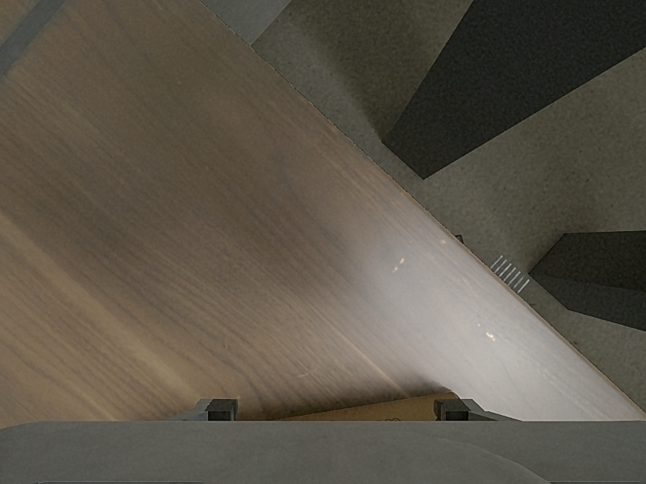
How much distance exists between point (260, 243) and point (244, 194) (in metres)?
0.038

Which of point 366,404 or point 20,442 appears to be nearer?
point 20,442

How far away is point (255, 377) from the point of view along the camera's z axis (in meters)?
0.346

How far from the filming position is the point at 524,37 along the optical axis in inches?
19.19

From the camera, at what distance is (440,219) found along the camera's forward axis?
3.998 ft

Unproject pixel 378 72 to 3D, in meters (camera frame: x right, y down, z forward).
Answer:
(0.142, -0.434, 1.218)

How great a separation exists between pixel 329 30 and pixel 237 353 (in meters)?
1.074

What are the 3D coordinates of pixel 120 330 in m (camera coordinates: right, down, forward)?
(-0.151, 0.066, 0.346)

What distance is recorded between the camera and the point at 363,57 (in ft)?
3.994

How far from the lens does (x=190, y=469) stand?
0.351 ft

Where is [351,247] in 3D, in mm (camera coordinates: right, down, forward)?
(21, 4, 346)

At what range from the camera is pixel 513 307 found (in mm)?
347

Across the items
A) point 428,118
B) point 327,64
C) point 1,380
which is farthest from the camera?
point 327,64

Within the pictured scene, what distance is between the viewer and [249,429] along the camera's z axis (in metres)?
0.129

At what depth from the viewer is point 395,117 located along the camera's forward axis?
1.218 m

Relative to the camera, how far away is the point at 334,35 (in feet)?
3.993

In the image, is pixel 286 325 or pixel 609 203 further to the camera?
pixel 609 203

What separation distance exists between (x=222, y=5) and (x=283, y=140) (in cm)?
76.8

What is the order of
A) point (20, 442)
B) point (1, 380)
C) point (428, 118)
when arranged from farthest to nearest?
point (428, 118) > point (1, 380) > point (20, 442)

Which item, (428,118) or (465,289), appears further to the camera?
(428,118)

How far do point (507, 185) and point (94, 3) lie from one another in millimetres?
1083

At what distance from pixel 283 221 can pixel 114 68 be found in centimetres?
16.7

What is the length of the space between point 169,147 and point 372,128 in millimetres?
932
